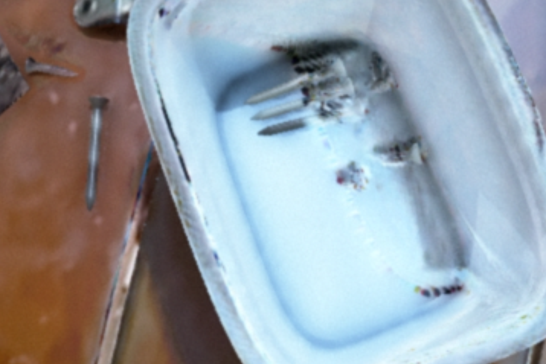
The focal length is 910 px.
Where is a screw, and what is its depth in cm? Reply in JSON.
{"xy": [267, 131], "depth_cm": 29.5}
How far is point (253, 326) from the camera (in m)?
0.223
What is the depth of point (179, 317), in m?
0.295
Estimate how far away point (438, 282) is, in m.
0.290
